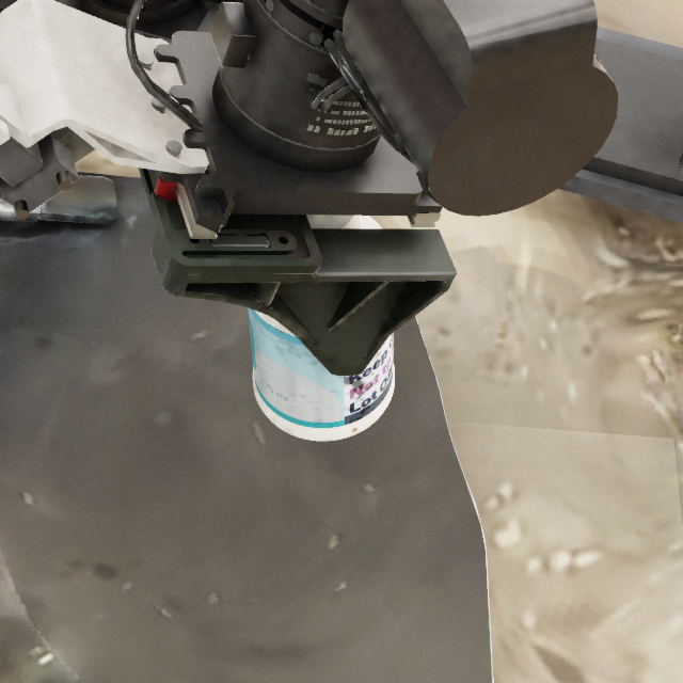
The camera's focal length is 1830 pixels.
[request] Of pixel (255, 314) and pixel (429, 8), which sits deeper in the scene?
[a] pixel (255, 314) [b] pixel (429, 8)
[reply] a
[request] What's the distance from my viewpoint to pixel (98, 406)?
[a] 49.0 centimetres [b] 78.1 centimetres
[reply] b
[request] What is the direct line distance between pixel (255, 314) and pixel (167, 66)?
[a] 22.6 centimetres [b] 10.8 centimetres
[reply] b
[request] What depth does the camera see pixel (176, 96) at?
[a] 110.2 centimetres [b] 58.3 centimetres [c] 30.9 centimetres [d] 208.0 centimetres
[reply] b
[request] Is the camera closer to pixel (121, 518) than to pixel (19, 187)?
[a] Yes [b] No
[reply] b
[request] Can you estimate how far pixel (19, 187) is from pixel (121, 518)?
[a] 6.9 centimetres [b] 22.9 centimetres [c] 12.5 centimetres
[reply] b
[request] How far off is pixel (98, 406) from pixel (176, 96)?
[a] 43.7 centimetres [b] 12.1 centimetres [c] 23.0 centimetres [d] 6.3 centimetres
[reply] c
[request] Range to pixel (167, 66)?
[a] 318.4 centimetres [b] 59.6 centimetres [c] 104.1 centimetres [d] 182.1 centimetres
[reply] b
